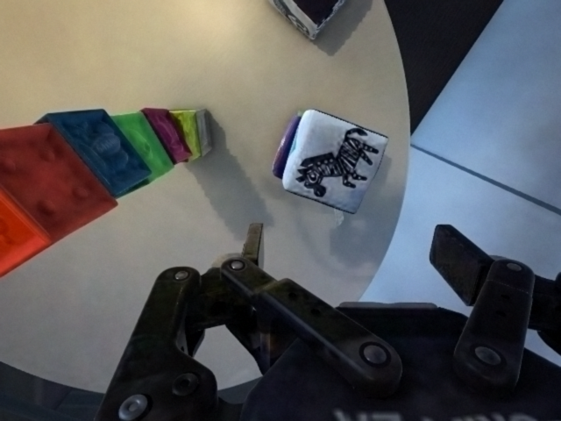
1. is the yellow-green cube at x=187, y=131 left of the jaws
yes
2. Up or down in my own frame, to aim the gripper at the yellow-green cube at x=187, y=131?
up
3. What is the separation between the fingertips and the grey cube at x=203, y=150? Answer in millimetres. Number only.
285
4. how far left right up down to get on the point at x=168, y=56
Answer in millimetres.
left 181, up 110
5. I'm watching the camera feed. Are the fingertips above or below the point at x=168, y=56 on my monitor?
below
